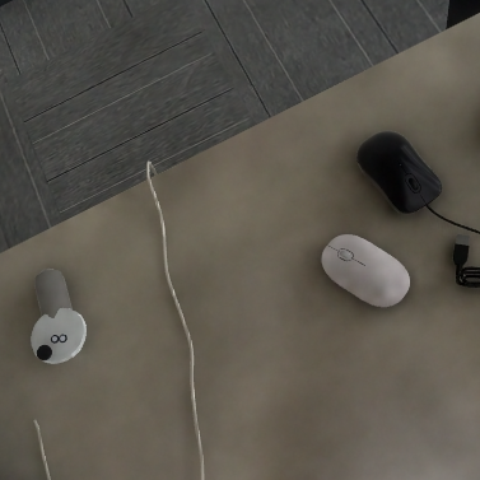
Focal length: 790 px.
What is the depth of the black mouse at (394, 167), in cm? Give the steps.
True size ≈ 9.9 cm
Edges: (370, 137), (425, 205)
Size in pixels = sqrt((425 - 370)^2 + (205 - 137)^2) = 87 px
Depth = focal length * true size / size in pixels = 790 * 9.9 / 87 = 89.9 cm
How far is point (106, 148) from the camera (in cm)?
188.1
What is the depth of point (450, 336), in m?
0.815
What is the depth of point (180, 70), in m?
1.911
